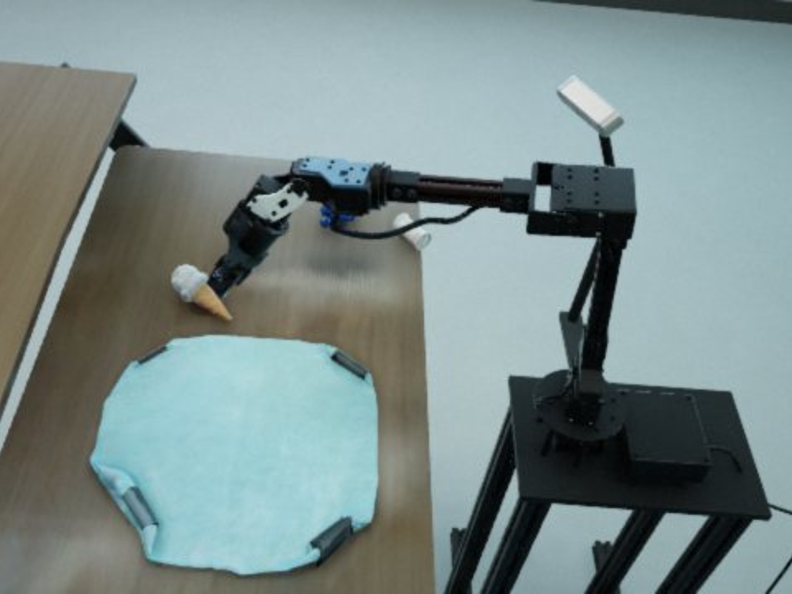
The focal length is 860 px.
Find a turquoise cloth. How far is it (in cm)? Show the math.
Location: (246, 489)
Endpoints: (95, 446), (377, 464)
Size in the image = sqrt((377 - 95)^2 + (464 - 446)^2) = 283 px
Physical size: about 30.9 cm
Depth = focal length * physical size / size in the image = 860 * 30.9 / 283 = 93.9 cm
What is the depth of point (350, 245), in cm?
121.2
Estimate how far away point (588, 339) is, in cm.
90.4
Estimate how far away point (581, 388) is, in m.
0.92
